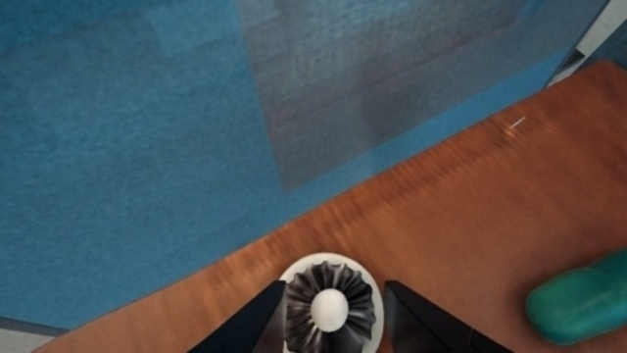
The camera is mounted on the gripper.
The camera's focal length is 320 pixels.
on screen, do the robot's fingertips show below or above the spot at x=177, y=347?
above
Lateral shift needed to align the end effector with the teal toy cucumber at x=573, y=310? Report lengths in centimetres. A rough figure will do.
right by 10 centimeters
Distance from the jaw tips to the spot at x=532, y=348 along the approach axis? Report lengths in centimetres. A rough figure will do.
2 centimeters
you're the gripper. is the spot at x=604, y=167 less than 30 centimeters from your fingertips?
yep
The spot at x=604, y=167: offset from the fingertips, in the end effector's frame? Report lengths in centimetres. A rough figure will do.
right by 16 centimeters, up by 3 centimeters and forward by 8 centimeters
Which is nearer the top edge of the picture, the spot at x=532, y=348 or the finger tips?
the finger tips
